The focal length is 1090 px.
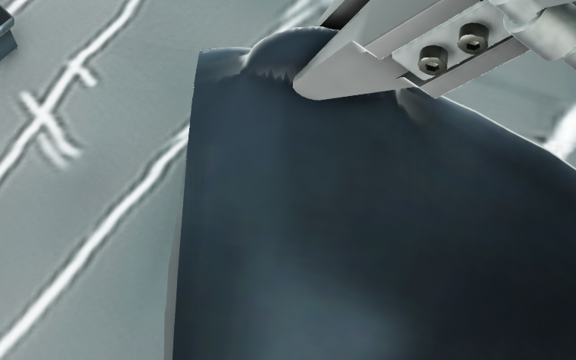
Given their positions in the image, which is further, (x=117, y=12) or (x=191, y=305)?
(x=117, y=12)

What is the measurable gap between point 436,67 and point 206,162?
0.069 m

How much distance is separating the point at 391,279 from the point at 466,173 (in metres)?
0.030

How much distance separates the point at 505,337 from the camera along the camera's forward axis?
0.259 meters

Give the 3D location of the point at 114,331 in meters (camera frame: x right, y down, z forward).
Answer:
(-0.075, 0.066, 0.468)

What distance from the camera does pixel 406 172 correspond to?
0.250 metres

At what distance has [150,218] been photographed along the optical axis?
0.502 metres

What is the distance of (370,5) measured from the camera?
215 millimetres

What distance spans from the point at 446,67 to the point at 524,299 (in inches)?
3.07

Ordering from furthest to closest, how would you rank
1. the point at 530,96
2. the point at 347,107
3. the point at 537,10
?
1. the point at 530,96
2. the point at 347,107
3. the point at 537,10

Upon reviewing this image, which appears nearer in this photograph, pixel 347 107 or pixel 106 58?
pixel 347 107

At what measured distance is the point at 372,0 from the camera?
0.215m

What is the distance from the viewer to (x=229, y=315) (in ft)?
0.833

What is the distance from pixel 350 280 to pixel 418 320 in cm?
1.9

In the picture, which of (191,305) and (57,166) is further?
(57,166)

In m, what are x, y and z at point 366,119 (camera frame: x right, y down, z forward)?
(0.018, -0.014, 0.245)

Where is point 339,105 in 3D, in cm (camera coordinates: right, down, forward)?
(1.2, -1.7, 24.5)

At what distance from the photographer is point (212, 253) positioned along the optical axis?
25.4 centimetres

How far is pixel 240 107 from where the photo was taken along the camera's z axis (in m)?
0.249

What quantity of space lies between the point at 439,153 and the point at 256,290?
0.173 feet

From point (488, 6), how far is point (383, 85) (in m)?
0.039

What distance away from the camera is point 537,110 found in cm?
51.3

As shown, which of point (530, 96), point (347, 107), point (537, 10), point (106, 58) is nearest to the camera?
point (537, 10)
